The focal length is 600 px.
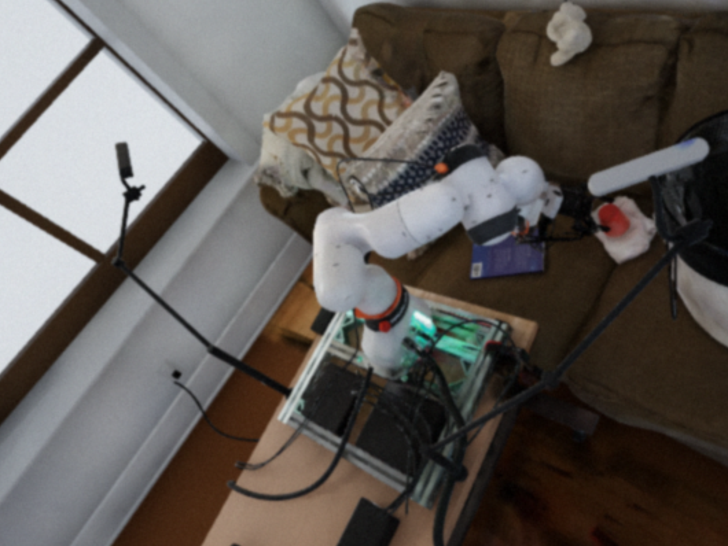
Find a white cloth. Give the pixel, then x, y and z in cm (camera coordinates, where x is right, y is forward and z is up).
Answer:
(638, 229), at (76.4, 166.8, 12.1)

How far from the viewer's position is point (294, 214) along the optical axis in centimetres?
227.1

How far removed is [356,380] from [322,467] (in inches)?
9.13

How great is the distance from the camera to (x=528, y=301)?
1.75 metres

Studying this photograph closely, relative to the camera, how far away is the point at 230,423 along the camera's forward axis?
9.074 feet

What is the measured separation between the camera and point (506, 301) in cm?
178.1

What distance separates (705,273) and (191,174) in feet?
6.95

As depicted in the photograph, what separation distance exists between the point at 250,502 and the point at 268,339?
4.395 feet

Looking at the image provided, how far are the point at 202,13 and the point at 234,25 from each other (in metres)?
0.14

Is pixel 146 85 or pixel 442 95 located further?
pixel 146 85

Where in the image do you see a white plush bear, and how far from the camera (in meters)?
(574, 39), 1.576 meters

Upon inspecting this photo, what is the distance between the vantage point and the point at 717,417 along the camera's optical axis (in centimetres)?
135.9

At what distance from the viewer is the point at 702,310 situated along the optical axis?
4.615 feet

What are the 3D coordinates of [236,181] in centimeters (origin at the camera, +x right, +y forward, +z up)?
(-55.7, 262.4, 40.1)

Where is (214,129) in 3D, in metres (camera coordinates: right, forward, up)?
(-0.610, 2.444, 0.588)

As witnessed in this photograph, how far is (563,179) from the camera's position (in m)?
1.92

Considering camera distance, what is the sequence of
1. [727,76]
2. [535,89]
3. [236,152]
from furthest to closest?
[236,152] > [535,89] > [727,76]

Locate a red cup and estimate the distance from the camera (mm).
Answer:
(610, 220), 1650 mm

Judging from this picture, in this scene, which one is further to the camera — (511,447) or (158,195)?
(158,195)

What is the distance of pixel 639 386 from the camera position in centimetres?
148.0
